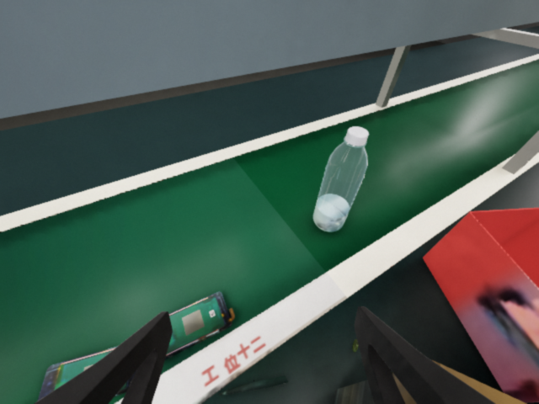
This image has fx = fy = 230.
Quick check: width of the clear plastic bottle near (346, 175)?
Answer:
roughly 6.2 cm
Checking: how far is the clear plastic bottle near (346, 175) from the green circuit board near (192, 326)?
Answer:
roughly 32.2 cm
